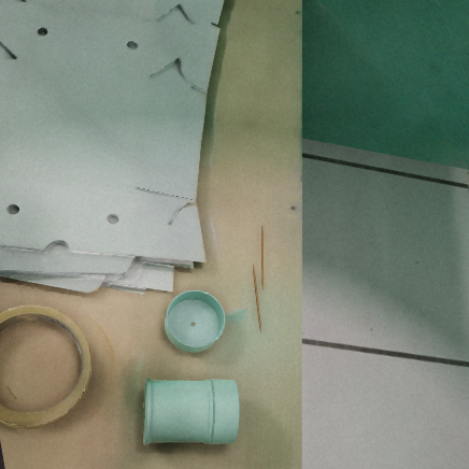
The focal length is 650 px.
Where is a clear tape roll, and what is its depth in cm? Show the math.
Location: (19, 422)
Endpoints: (30, 305), (30, 429)
Apparent span = 429 − 305 = 124 px
Real span ≈ 9.4 cm
Depth = focal length × real span / apparent span = 650 × 9.4 / 124 = 49.3 cm
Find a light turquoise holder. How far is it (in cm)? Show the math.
Location: (213, 415)
Endpoints: (191, 380), (191, 442)
Apparent span = 442 − 380 = 62 px
Real span ≈ 4.5 cm
Depth = focal length × real span / apparent span = 650 × 4.5 / 62 = 47.2 cm
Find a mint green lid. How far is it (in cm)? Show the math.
Location: (194, 340)
Endpoints: (185, 350), (204, 291)
Apparent span = √((204 − 185)² + (350 − 291)²) = 62 px
Real span ≈ 5.1 cm
Depth = focal length × real span / apparent span = 650 × 5.1 / 62 = 53.5 cm
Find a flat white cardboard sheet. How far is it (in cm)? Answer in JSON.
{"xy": [51, 124], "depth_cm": 56.4}
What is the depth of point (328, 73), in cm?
85.1
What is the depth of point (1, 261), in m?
0.515
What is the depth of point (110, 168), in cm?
56.2
